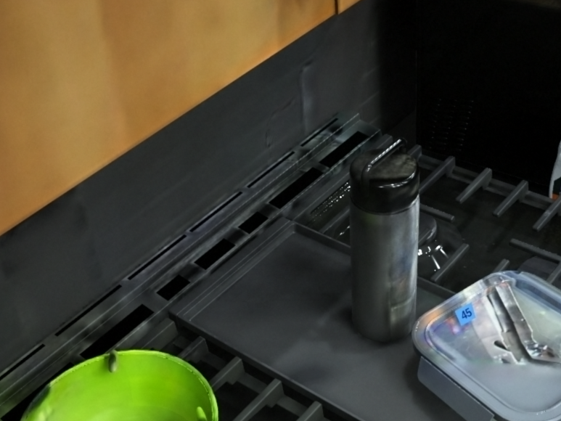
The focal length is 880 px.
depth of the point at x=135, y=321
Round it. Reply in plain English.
Close to 42 inches.
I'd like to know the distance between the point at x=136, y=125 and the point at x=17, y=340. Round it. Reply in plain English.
It comes to 19 inches.
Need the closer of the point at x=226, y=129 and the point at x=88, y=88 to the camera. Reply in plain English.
I'd say the point at x=88, y=88.
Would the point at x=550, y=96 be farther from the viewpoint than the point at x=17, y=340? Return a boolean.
True
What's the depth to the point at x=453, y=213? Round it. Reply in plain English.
About 52 inches.
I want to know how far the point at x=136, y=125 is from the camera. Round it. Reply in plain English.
About 25 inches.
